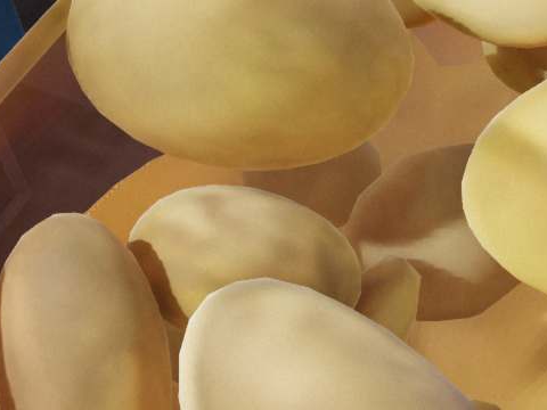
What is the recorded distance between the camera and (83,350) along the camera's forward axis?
28.8cm

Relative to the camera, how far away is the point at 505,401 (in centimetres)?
34.8

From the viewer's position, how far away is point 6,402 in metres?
0.298

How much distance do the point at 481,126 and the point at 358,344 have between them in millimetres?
171

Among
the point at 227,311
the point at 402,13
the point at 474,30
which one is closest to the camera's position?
the point at 227,311

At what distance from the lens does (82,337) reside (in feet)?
0.946

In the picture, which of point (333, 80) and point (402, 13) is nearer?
point (333, 80)

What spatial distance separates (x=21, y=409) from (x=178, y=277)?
0.128ft

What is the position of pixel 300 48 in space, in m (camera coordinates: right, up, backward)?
(0.005, 0.031, -0.309)

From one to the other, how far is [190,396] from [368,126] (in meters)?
0.090

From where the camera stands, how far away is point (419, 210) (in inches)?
13.79

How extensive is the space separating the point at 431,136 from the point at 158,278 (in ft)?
0.422

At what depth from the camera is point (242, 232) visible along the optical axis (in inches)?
11.88

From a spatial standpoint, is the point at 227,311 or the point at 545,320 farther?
the point at 545,320

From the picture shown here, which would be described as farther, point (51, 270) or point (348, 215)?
point (348, 215)

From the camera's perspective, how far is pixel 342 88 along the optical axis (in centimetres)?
31.6

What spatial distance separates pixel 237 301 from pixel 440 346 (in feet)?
0.366

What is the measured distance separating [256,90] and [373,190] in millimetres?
67

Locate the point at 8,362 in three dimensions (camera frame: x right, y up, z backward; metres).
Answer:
(-0.051, -0.030, -0.296)

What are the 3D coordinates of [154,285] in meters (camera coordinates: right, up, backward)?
(-0.023, -0.016, -0.302)

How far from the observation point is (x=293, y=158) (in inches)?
12.78

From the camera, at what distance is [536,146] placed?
0.301m

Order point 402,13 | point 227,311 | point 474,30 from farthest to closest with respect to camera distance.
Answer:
point 402,13 → point 474,30 → point 227,311
